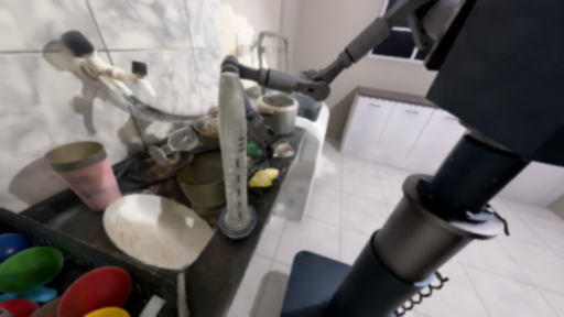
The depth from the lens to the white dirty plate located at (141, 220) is 19 inches.
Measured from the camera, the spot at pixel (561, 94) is 6 inches away.
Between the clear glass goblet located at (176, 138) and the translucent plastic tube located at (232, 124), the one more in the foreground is the translucent plastic tube.
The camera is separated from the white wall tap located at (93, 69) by 17 inches.
